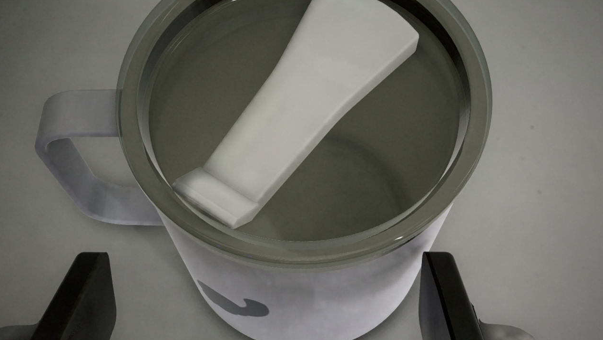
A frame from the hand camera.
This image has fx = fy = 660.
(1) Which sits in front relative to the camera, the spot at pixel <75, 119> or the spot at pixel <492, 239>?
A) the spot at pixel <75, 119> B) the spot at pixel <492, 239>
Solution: A
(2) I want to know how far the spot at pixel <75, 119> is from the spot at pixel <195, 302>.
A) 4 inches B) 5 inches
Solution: A
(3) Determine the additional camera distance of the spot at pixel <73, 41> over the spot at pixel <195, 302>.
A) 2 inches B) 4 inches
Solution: A
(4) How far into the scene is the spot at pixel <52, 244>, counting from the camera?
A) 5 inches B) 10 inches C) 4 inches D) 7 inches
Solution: B
